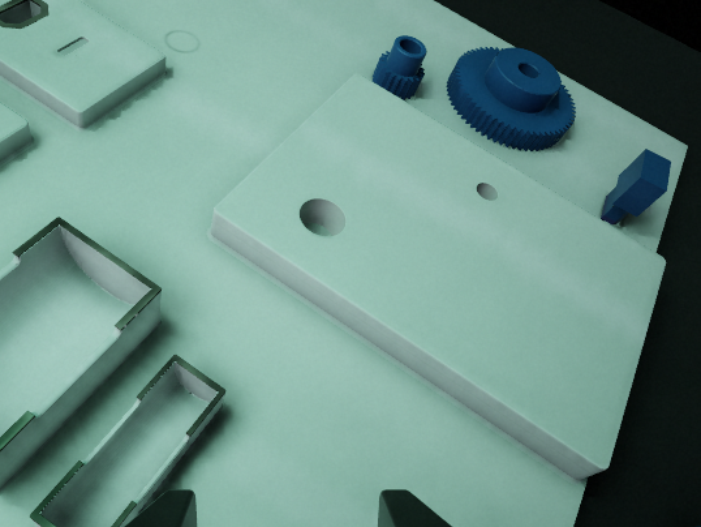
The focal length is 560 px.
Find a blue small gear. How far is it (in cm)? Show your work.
Position in the image: (399, 81)
Edges: (381, 55), (423, 76)
Apparent size = sqrt((423 - 381)^2 + (76 - 55)^2) = 47 px
Actual size: about 2.1 cm
Distance = focal length * actual size / apparent size = 560 * 2.1 / 47 = 25.0 cm
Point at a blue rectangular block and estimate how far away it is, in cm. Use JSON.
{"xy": [626, 198], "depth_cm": 23.6}
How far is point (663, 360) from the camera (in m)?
0.225
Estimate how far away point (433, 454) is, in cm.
17.6
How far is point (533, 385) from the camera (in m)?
0.181
